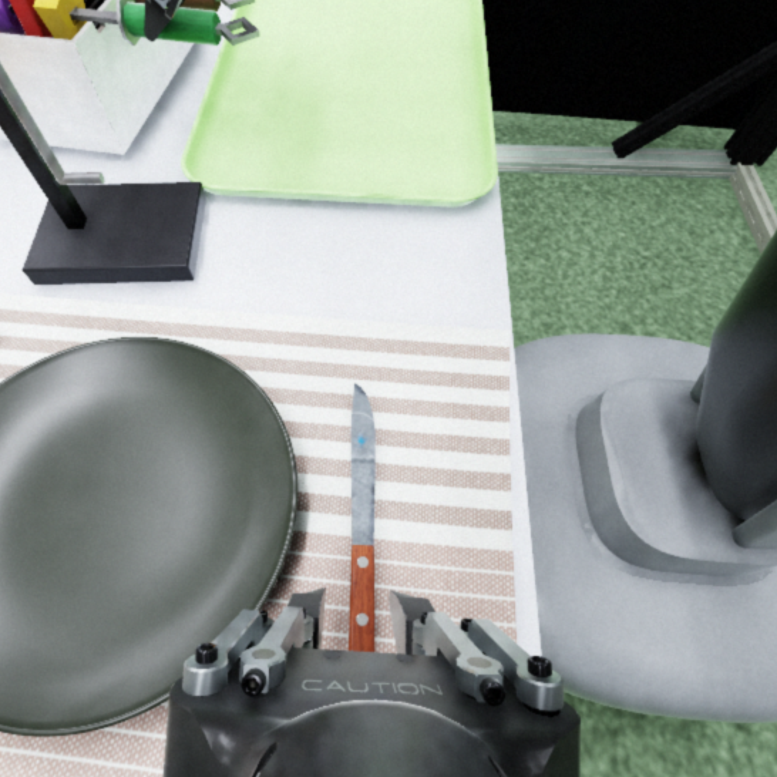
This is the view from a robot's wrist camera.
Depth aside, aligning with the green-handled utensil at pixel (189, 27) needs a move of 12 centimeters to the left and 37 centimeters up.
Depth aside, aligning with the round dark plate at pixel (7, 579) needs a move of 18 centimeters to the left and 0 centimeters up.
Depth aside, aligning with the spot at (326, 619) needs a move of 2 centimeters to the left and 2 centimeters down.
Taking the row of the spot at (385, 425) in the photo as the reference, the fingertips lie below it.
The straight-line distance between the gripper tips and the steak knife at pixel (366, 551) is 3 centimeters.
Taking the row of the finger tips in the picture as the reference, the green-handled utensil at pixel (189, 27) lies above it.
